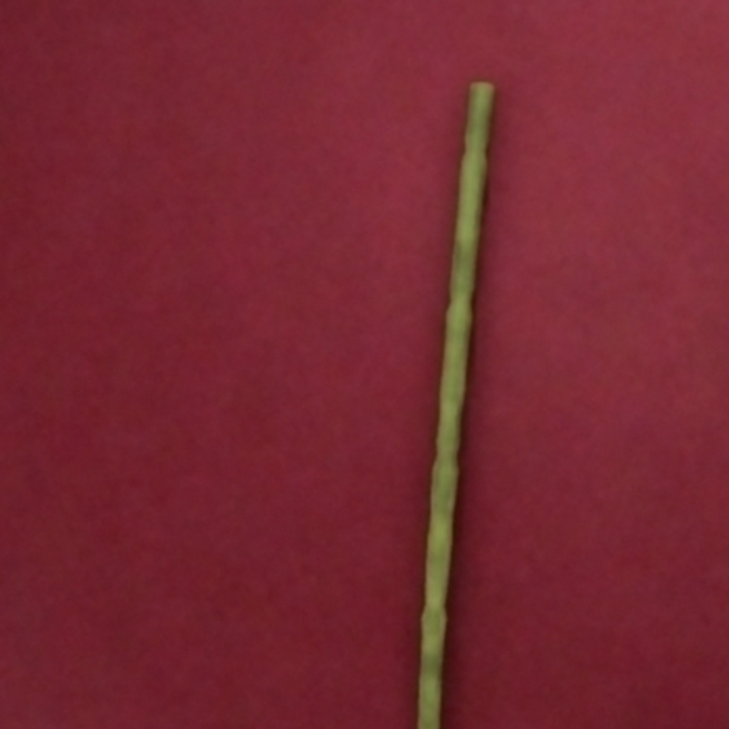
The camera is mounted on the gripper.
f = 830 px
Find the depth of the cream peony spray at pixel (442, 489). 8.1 inches
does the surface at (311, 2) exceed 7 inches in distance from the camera Yes
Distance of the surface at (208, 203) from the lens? 9.5 inches
